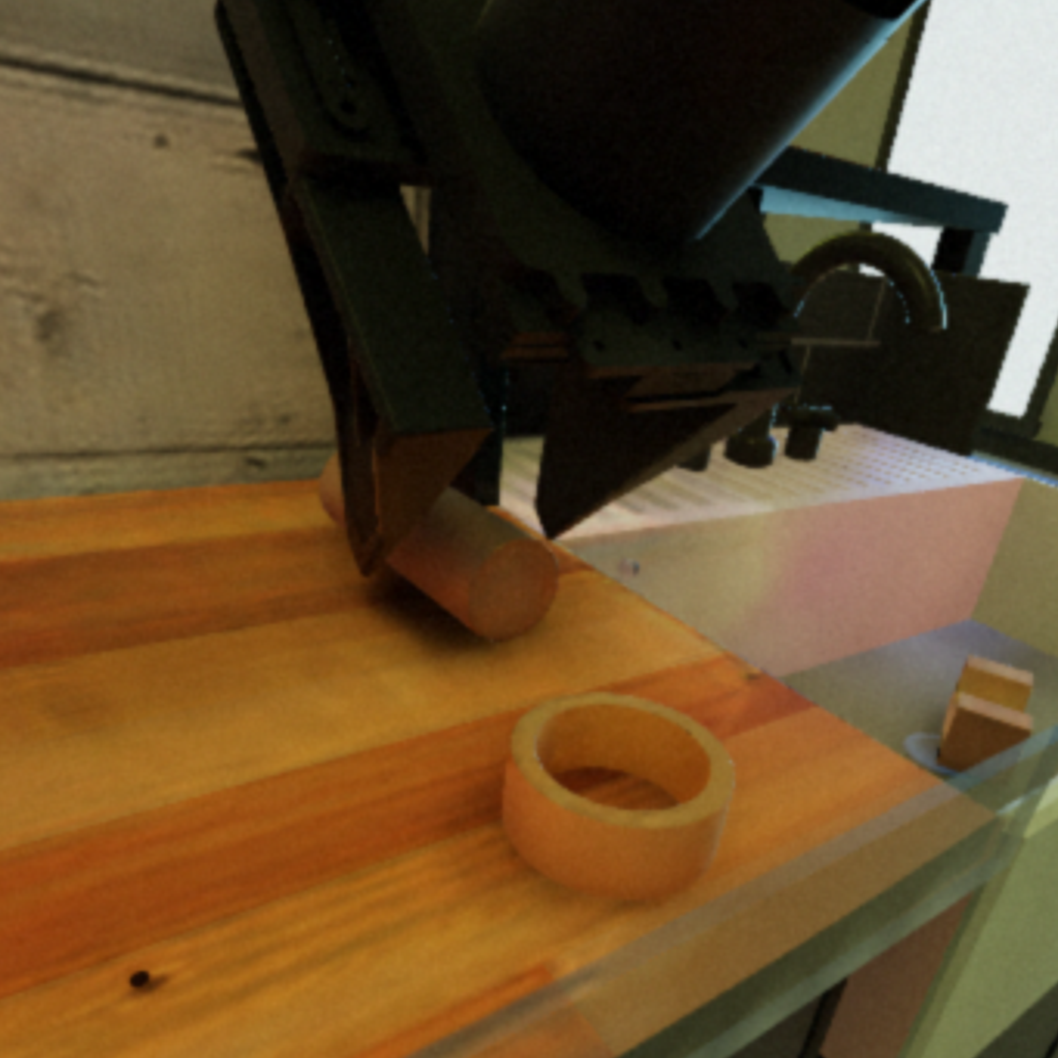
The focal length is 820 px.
will need to grip the wooden ring seen at <618, 851>, how wide is it
(in cm)
4
From the camera's point of view, which is nearer: the long pale wooden cylinder seen at <473, 584> or the wooden ring seen at <618, 851>?
wooden ring
Checking: how far is the long pale wooden cylinder seen at <473, 584> from the wooden ring seen at <618, 851>? (in cm)
9
